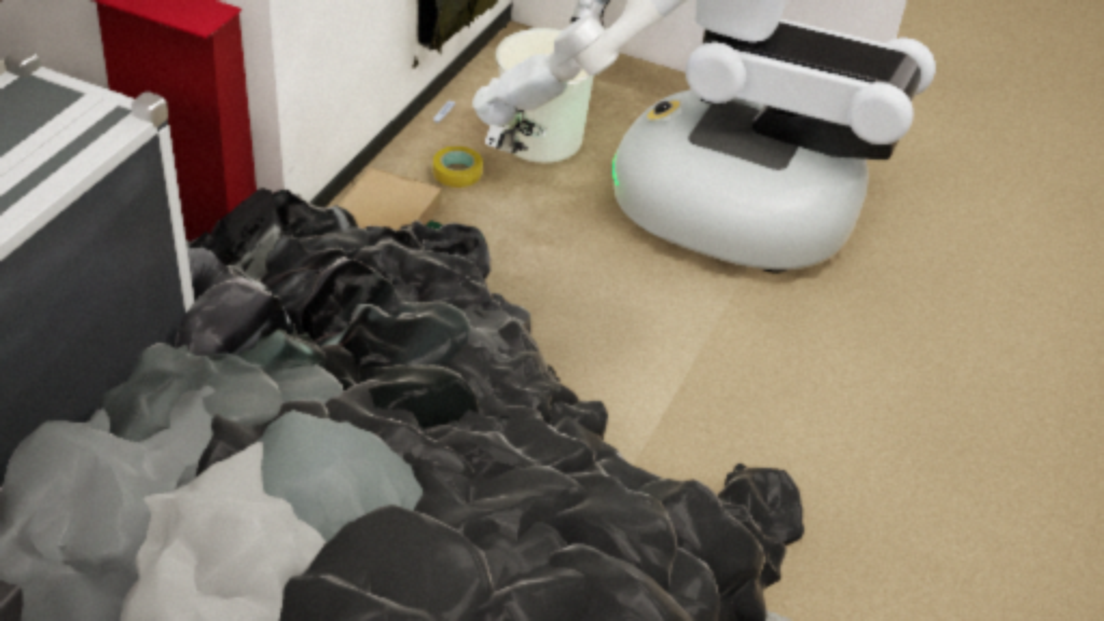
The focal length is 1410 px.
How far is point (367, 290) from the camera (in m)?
2.98
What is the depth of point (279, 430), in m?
2.42
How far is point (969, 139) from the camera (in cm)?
388.6
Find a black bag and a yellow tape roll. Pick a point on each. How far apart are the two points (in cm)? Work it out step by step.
Black bag: pixel (466, 238), depth ~ 328.5 cm
Yellow tape roll: pixel (462, 182), depth ~ 356.7 cm
Difference across the image ~ 15.8 cm
Depth difference = 356.7 - 328.5 = 28.2 cm
Distance = sqrt(difference across the image**2 + depth difference**2) = sqrt(15.8**2 + 28.2**2) = 32.3 cm
